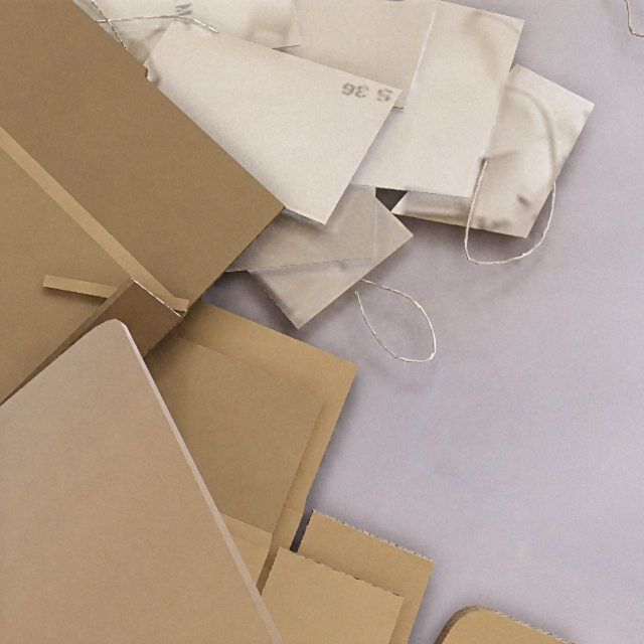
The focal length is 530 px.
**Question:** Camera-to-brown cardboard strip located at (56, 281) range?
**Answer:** Measured from the camera, the brown cardboard strip located at (56, 281) is 18.5 cm away.

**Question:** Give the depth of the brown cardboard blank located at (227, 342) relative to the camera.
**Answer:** Looking through the camera, the brown cardboard blank located at (227, 342) is about 19.3 cm away.

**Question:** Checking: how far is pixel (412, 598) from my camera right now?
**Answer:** The distance between the camera and pixel (412, 598) comes out to 17.9 cm.

